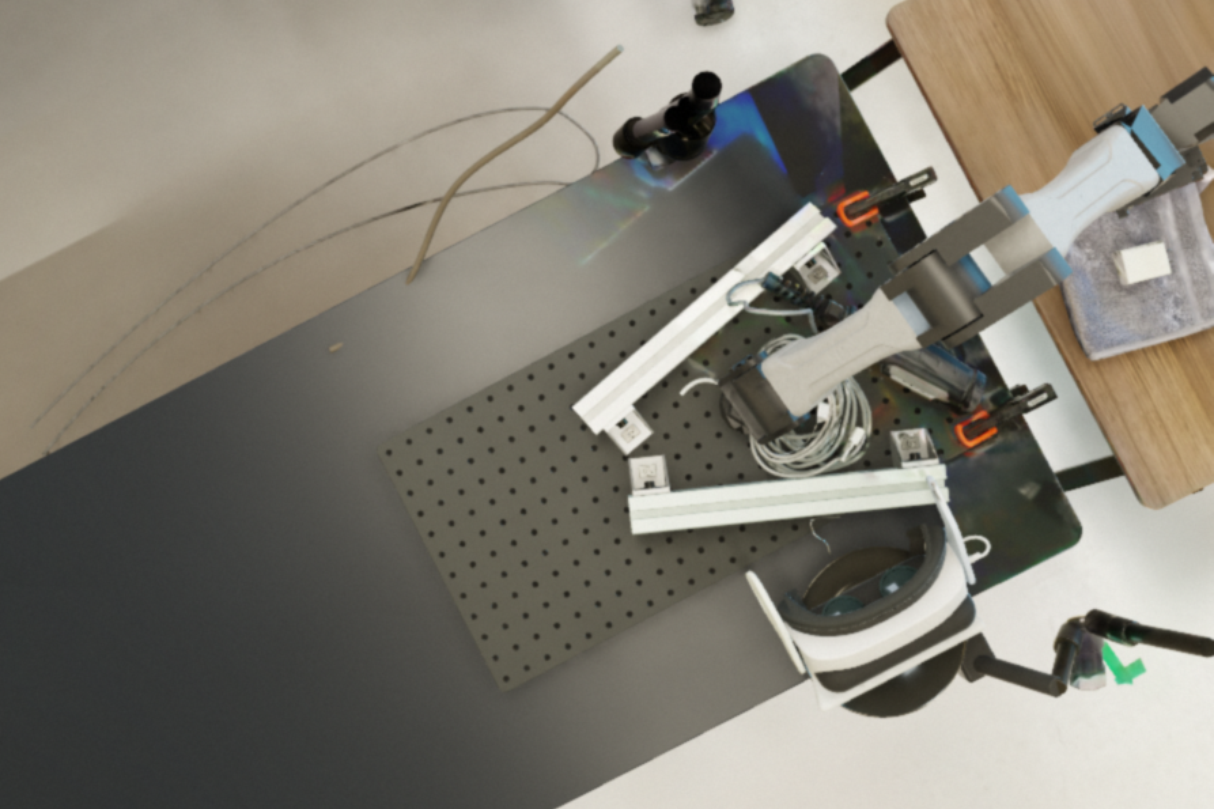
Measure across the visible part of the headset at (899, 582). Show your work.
Physical size ≈ 20.1 cm
Edge pixels: (784, 644), (965, 548)
Apparent size = sqrt((965 - 784)^2 + (644 - 548)^2) = 205 px
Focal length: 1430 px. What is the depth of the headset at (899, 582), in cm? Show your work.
Distance = focal length * physical size / apparent size = 1430 * 20.1 / 205 = 140.2 cm
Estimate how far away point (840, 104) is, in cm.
155.9
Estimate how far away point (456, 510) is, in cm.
154.9
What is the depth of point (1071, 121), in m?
1.590
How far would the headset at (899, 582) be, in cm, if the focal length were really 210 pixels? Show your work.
Distance = focal length * physical size / apparent size = 210 * 20.1 / 205 = 20.6 cm
